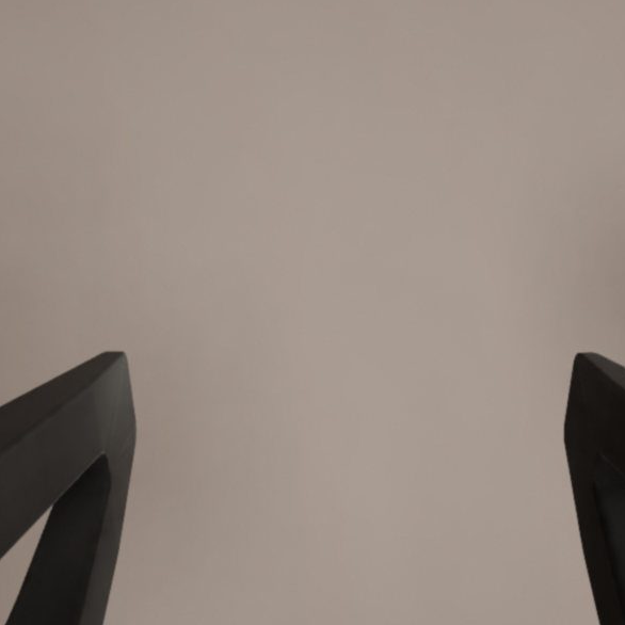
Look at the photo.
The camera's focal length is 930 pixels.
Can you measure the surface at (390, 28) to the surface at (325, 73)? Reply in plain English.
roughly 3.1 centimetres
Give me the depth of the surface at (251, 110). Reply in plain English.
Its depth is about 35.1 centimetres.
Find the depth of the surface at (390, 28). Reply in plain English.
Somewhere near 35.6 centimetres.
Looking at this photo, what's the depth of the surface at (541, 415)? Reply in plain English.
Approximately 34.6 centimetres.
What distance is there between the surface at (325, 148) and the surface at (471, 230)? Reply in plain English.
~6.3 centimetres
